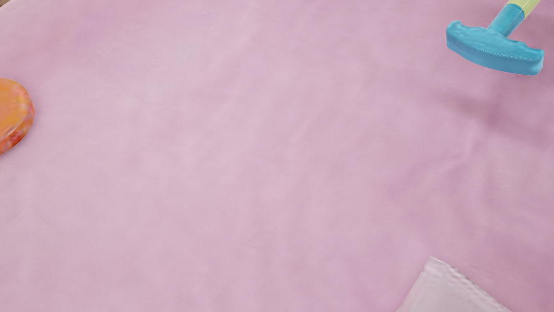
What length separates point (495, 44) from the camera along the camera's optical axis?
49.2cm

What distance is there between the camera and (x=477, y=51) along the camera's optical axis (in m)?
0.495

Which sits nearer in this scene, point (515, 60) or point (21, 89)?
point (515, 60)

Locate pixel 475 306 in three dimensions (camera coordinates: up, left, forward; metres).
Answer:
(-0.089, -0.117, 0.420)

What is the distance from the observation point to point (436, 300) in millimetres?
425

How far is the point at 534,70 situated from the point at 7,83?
1.346 feet

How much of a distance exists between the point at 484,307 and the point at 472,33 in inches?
7.72

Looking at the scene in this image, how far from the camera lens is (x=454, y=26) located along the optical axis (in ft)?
1.685

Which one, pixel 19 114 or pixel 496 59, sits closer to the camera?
pixel 496 59

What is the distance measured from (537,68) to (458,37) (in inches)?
2.30

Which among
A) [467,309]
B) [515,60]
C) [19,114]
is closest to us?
[467,309]

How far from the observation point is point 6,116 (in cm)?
55.9

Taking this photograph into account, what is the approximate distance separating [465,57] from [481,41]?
17 mm

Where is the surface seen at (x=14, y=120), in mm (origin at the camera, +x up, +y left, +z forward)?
(28, 204, 554)

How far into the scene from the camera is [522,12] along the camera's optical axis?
1.693 feet

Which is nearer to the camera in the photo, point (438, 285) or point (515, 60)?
point (438, 285)

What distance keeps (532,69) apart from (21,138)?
38.4cm

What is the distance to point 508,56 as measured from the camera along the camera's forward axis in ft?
1.583

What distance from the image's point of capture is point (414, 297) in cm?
42.9

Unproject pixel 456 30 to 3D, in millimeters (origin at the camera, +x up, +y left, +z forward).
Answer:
(90, -129, 510)

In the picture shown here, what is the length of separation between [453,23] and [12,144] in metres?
0.346

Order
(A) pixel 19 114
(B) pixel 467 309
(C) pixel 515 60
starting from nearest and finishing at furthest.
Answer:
(B) pixel 467 309, (C) pixel 515 60, (A) pixel 19 114

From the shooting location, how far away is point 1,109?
0.564m
